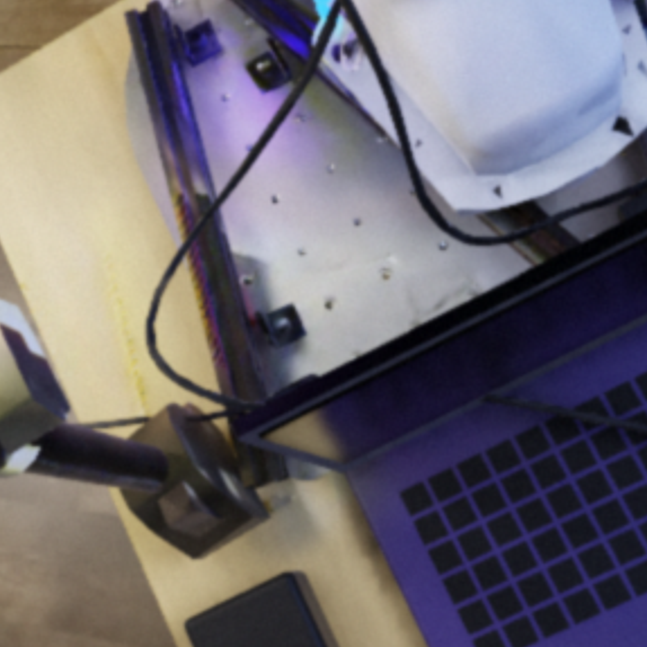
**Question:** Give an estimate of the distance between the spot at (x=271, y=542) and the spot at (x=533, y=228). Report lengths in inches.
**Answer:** ~10.2 in

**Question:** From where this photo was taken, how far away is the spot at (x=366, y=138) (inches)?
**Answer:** ~32.7 in

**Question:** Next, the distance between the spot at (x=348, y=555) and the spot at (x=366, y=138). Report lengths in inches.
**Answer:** ~10.5 in

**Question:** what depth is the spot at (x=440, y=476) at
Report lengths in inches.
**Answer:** ~30.5 in

